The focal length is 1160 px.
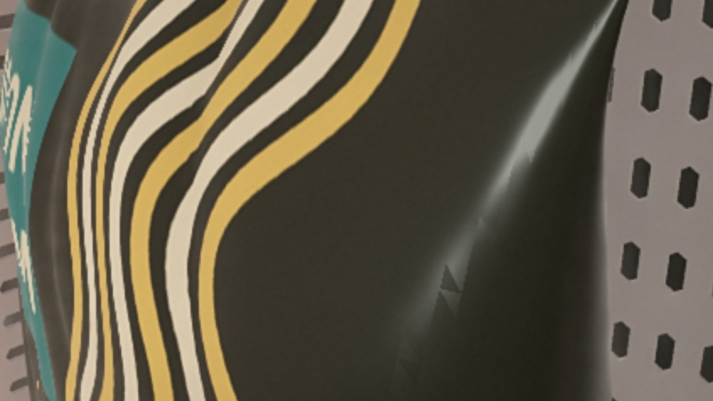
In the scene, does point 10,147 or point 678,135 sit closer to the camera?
point 10,147

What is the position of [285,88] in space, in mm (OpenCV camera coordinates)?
(-6, -9, 91)

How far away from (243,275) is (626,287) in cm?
11.5

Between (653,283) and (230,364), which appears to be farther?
(653,283)

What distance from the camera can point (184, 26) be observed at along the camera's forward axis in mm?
108

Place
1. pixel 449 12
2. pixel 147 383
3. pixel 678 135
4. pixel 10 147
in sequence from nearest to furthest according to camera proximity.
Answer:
pixel 449 12 → pixel 147 383 → pixel 10 147 → pixel 678 135

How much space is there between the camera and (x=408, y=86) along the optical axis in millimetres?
81

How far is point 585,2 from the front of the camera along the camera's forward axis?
72 millimetres

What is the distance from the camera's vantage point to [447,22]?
0.260ft

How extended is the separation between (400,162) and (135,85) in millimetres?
39

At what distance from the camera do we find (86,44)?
13.2 cm

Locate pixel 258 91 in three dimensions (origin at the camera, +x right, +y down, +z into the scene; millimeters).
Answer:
(-8, -9, 93)

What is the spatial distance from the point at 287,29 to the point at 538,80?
0.027 m

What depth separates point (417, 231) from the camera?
79 mm

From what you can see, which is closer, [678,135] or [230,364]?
[230,364]

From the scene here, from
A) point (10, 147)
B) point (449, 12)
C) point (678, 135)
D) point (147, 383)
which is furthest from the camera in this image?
point (678, 135)

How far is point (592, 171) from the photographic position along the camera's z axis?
7.5cm

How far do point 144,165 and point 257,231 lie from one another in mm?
21

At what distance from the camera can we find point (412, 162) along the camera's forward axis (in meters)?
0.080

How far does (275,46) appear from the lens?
3.69 inches

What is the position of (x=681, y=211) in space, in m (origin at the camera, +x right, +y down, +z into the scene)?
(0.050, 0.002, 0.183)

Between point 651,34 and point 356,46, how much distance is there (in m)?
0.101
